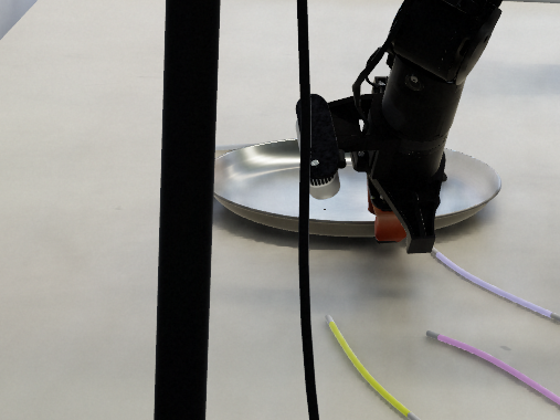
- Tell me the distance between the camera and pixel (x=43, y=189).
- It's roughly 205cm from the lens.
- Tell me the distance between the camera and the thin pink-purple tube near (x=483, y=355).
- It's roughly 166cm from the lens.
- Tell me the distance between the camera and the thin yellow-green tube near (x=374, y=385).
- It's roughly 160cm from the lens.
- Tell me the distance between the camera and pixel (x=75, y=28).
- It's roughly 265cm from the lens.
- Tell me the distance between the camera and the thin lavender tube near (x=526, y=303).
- It's roughly 177cm from the lens.
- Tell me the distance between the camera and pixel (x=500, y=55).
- It's roughly 255cm from the lens.
